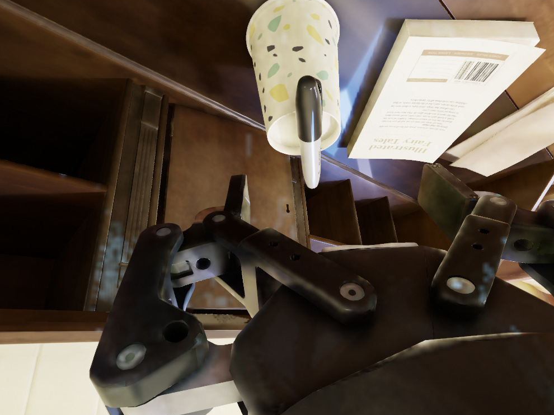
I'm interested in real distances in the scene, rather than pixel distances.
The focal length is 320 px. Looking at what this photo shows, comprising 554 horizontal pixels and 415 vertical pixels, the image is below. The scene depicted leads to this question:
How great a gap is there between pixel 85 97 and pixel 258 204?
0.725ft

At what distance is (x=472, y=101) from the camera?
35.6cm

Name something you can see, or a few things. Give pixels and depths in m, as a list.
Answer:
- marker pen (311, 164): 0.267 m
- beige paper (493, 157): 0.508 m

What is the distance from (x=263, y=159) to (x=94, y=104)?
0.20 m

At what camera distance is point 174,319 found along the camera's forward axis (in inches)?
2.99

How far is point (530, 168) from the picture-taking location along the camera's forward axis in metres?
0.56

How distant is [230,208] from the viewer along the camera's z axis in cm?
12.6

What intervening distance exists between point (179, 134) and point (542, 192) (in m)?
0.59

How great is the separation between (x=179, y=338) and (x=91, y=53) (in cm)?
32.1

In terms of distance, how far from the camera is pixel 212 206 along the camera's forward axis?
33.7cm

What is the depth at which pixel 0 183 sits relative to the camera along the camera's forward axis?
25.2cm

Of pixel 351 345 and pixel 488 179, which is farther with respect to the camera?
pixel 488 179

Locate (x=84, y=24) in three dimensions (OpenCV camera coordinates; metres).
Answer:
(-0.167, -0.159, 0.278)

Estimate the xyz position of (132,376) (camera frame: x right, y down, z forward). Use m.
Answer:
(-0.029, 0.034, 0.065)

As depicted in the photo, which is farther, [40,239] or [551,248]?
[40,239]

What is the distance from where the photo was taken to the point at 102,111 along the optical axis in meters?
0.37

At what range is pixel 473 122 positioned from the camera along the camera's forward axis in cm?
43.8

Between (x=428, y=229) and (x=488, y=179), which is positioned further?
(x=428, y=229)
